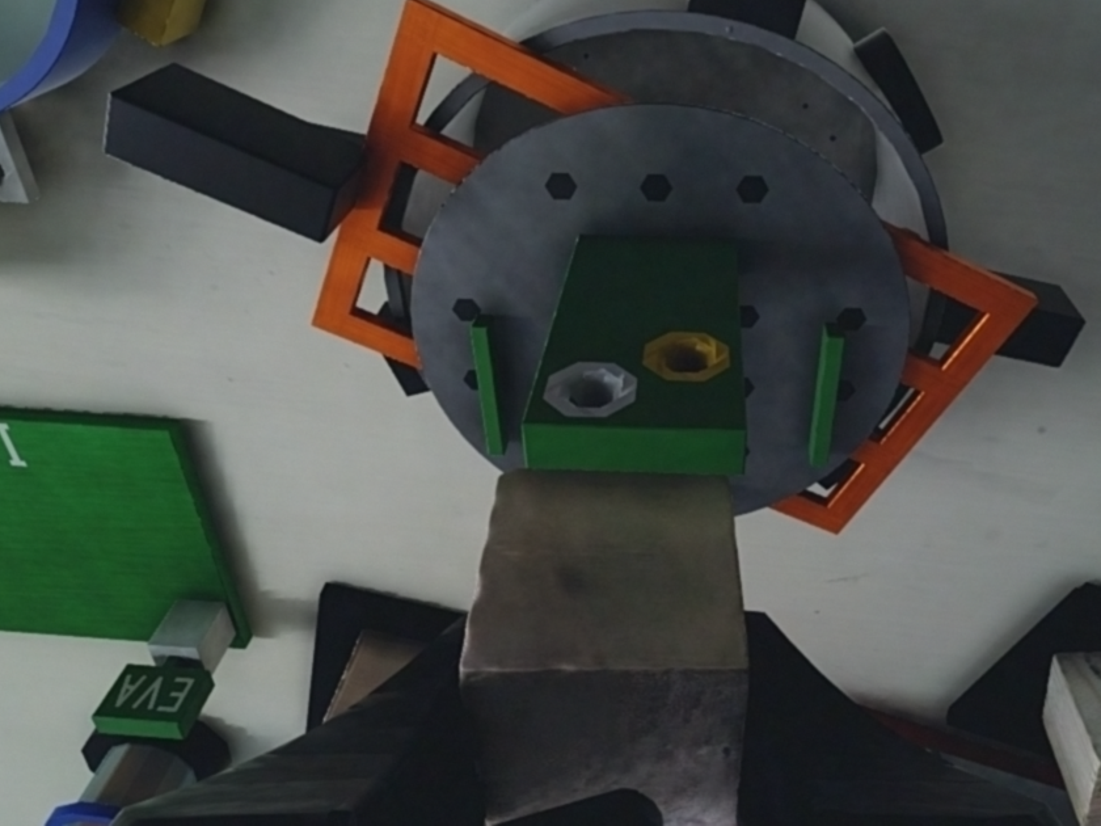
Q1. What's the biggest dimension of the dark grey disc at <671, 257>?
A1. 4.4 inches

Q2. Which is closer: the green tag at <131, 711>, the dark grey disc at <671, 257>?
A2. The dark grey disc

